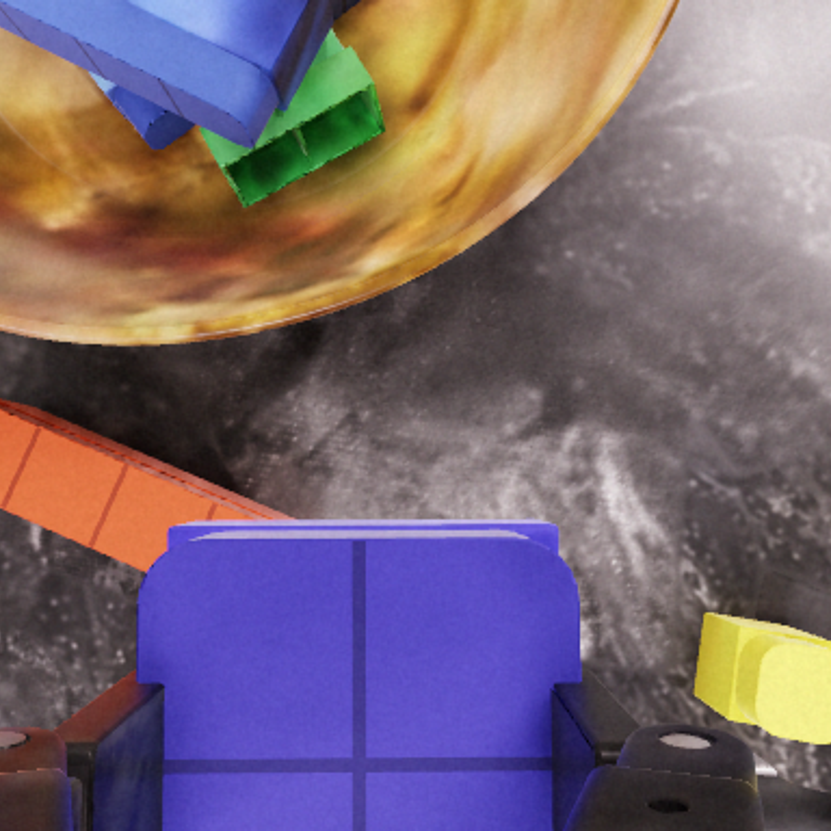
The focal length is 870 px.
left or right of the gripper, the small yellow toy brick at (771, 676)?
right
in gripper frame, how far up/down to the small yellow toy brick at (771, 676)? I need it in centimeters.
down 2.1
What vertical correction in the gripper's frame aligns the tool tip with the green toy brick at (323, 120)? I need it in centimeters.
up 17.9
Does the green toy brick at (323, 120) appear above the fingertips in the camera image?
yes
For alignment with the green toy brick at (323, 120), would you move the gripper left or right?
left
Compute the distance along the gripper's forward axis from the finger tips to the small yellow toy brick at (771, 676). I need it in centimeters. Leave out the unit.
13.9
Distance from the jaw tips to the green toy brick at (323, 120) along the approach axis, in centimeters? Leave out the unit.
19.6
